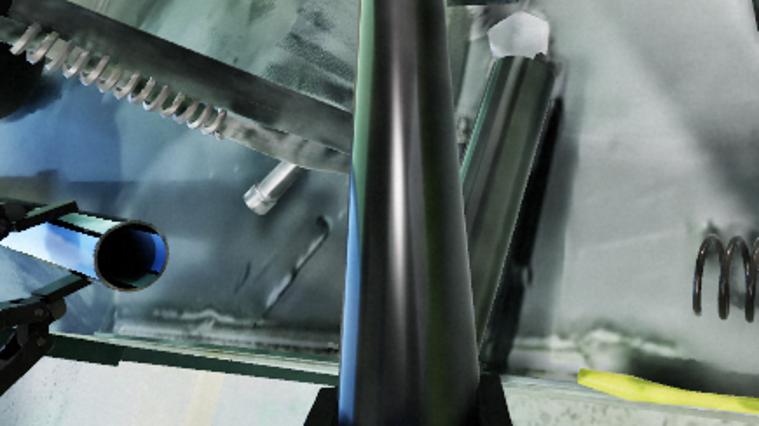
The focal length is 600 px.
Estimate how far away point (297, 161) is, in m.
0.30
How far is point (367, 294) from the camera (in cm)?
15.0
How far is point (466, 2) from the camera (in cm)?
37.8
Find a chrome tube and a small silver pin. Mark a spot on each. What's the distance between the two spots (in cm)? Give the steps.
Chrome tube: at (143, 250), depth ≈ 37.3 cm
Small silver pin: at (271, 185), depth ≈ 42.3 cm
Difference across the image ≈ 7.7 cm
Depth difference = 42.3 − 37.3 = 5.0 cm
Distance = √(difference across the image² + depth difference²) = √(7.7² + 5.0²) = 9.2 cm
